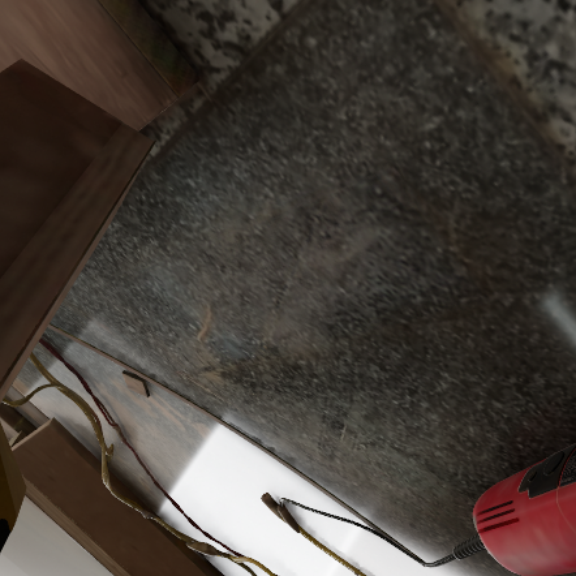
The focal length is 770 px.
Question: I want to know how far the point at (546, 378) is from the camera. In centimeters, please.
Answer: 43.9 cm.

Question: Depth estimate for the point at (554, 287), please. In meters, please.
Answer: 0.389 m.

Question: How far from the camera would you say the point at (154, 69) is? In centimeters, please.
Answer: 41.2 cm.

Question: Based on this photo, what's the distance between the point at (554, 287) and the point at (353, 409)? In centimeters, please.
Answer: 23.2 cm.

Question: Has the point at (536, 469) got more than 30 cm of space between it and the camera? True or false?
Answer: True.

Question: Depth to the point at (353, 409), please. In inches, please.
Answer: 23.0 in.

